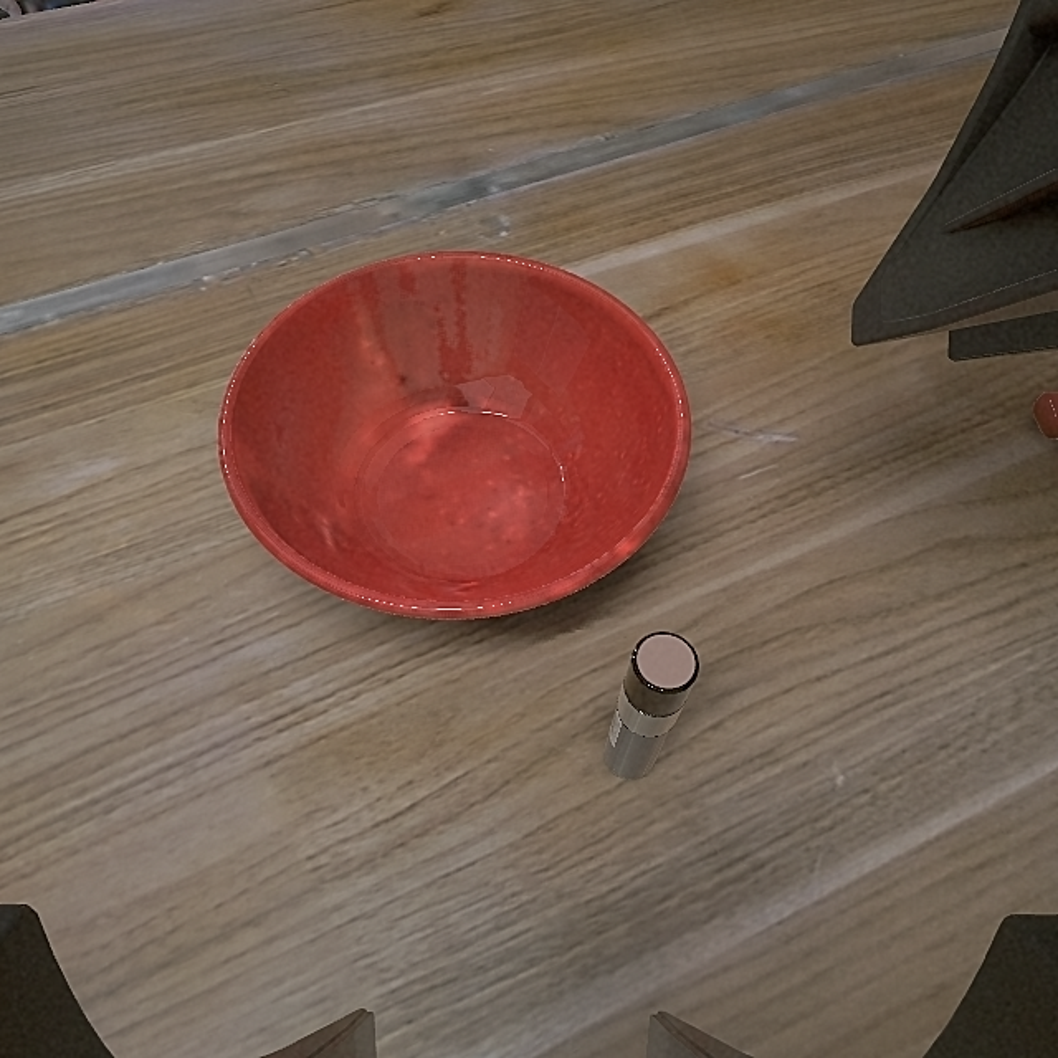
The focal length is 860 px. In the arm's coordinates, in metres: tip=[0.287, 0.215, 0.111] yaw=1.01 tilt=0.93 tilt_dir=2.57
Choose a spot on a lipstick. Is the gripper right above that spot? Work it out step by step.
Lipstick: pixel (675, 658)
Spot straight below the gripper: (506, 1053)
Error right in the image ~ 0.042 m
Error up in the image ~ 0.087 m
Image right, in the arm's axes = (cos(yaw), sin(yaw)) = (cos(1.01), sin(1.01)) = (0.532, 0.847)
Image up, in the arm's axes = (-sin(yaw), cos(yaw)) = (-0.847, 0.532)
Move = error right * image right + error up * image up = 0.042 * (0.532, 0.847) + 0.087 * (-0.847, 0.532) = (-0.051, 0.082) m
New position = tip + move = (0.287, 0.215) + (-0.051, 0.082) = (0.236, 0.297) m
Length of the move = sqrt((-0.051)**2 + 0.082**2) = 0.097 m
Lined up (within 0.02 m)? 0.097 >= 0.02, so no
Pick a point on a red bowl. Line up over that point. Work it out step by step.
Red bowl: pixel (470, 410)
Spot straight below the gripper: (506, 1053)
Error right in the image ~ -0.019 m
Error up in the image ~ 0.231 m
Image right, in the arm's axes = (cos(yaw), sin(yaw)) = (cos(1.01), sin(1.01)) = (0.532, 0.847)
Image up, in the arm's axes = (-sin(yaw), cos(yaw)) = (-0.847, 0.532)
Move = error right * image right + error up * image up = -0.019 * (0.532, 0.847) + 0.231 * (-0.847, 0.532) = (-0.206, 0.107) m
New position = tip + move = (0.287, 0.215) + (-0.206, 0.107) = (0.081, 0.322) m
Length of the move = sqrt((-0.206)**2 + 0.107**2) = 0.232 m
Lined up before moving (within 0.02 m)? 0.232 >= 0.02, so no
